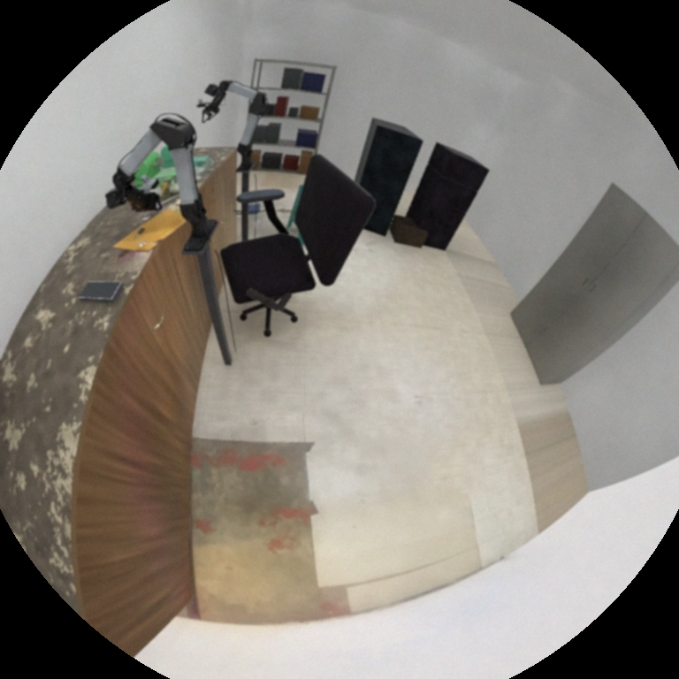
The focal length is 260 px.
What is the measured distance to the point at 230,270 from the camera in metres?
1.28

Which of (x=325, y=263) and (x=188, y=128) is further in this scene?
(x=325, y=263)

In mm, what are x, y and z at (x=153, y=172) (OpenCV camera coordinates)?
(-921, -824, 874)

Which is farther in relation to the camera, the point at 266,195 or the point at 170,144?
the point at 266,195

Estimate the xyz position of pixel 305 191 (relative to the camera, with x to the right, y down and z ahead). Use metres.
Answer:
(-0.193, -0.841, 1.314)

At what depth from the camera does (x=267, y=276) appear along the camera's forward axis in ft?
4.22

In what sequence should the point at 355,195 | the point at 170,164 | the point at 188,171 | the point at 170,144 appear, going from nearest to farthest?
the point at 170,144, the point at 188,171, the point at 355,195, the point at 170,164

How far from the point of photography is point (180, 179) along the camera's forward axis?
1.950 ft

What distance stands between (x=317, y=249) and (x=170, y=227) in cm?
71.4

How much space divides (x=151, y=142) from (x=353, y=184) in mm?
812

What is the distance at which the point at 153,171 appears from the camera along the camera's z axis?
87.1 centimetres

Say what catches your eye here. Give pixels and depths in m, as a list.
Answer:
- yellow board (155,233): 0.778 m
- black office chair (276,292): 1.286 m
- black mobile phone (93,293): 0.558 m

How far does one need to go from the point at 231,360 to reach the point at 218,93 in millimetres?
1604

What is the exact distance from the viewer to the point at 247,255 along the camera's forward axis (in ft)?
4.42

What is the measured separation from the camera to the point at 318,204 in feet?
3.95

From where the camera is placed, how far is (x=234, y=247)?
53.80 inches

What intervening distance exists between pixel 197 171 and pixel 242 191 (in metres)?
0.33

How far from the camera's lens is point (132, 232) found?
29.92 inches
